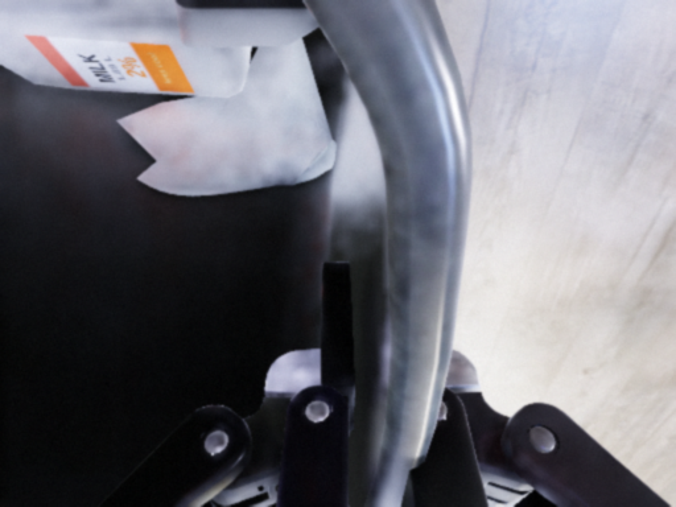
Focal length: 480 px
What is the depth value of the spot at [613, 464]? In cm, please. around 8.1 centimeters
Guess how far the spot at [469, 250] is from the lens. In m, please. around 0.827 meters
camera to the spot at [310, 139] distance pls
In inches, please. around 13.5 inches
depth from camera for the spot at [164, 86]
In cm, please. around 38.2 centimeters
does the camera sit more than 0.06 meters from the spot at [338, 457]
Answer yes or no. yes
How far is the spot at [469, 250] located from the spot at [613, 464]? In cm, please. around 76.8 centimeters
